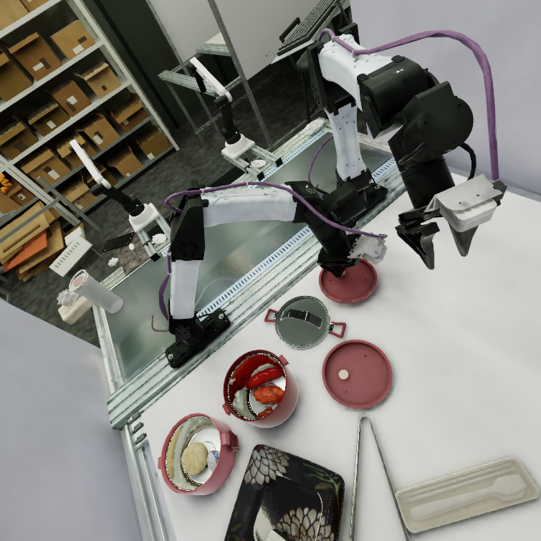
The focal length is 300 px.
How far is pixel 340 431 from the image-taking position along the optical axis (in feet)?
1.978

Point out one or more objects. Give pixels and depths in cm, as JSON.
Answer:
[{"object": "beige cutlery case", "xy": [470, 488], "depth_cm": 47.0}, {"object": "red sausage", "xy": [270, 373], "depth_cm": 69.1}, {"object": "red round lid", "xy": [347, 365], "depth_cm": 66.9}, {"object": "grey lunch box lid", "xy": [298, 323], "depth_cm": 75.5}, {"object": "pinkish red lunch box container", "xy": [206, 431], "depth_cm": 69.7}]

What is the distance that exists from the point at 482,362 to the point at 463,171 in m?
0.604

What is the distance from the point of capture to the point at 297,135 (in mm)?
1321

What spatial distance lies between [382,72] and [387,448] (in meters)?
0.624

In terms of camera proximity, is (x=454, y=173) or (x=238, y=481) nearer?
(x=238, y=481)

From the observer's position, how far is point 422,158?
0.371 m

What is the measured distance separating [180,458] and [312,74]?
86.2cm

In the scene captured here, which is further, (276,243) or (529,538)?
(276,243)

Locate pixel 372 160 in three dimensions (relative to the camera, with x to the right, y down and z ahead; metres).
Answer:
(0.354, -0.381, 1.038)

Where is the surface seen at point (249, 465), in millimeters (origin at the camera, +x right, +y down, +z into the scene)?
(-43, 392, 604)

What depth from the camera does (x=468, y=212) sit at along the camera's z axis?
0.326 m

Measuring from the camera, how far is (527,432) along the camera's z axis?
1.641ft

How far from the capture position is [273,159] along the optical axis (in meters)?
1.224

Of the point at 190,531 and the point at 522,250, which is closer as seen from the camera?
the point at 190,531

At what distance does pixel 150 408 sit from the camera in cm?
79.6

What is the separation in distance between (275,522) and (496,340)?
1.791 ft

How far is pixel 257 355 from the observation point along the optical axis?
0.673m
